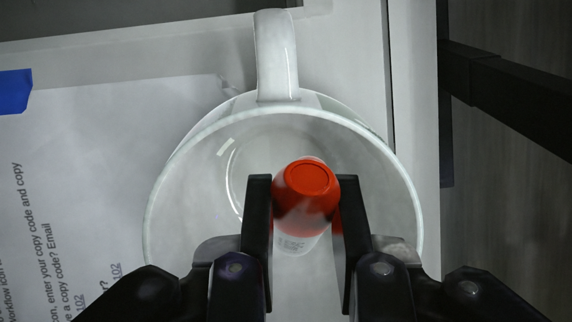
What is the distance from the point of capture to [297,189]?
13.4 centimetres

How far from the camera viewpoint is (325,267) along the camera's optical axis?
0.30m

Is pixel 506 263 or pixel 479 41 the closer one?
pixel 479 41

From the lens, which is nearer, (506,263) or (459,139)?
(459,139)

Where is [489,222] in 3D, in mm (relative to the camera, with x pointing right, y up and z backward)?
(534, -162, -1415)

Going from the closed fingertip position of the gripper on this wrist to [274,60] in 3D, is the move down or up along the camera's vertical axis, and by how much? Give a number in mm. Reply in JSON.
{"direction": "up", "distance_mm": 52}

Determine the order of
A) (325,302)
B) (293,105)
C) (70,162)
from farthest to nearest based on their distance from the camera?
(70,162), (325,302), (293,105)

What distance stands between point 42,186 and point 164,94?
0.09m

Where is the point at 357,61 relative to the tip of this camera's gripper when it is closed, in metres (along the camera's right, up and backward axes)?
(0.034, 0.066, -0.126)

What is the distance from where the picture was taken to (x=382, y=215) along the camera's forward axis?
0.925 feet

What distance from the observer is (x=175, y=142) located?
30.7 cm

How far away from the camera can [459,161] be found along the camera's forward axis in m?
1.36

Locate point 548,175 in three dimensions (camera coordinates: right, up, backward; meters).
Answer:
(0.668, -0.038, -1.373)

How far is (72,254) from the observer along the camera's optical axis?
32.8 centimetres

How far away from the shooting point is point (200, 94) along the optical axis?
0.978 feet

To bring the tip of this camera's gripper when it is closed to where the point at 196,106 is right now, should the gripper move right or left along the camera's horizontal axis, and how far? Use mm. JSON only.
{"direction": "left", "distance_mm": 55}

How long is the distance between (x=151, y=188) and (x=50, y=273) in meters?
0.09

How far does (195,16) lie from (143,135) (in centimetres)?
11.9

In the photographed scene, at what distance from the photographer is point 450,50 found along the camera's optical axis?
39.55 inches

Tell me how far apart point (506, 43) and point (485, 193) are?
1.242 ft

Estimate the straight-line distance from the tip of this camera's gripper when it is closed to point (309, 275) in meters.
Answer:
0.14

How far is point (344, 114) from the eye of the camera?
219 mm

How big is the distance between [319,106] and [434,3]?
5.36 inches

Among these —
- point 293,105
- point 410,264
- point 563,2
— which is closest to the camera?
point 410,264

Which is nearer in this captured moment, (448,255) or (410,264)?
(410,264)

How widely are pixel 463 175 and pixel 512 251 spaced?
26.4cm

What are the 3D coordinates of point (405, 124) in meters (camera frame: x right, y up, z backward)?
(0.068, 0.021, -0.306)
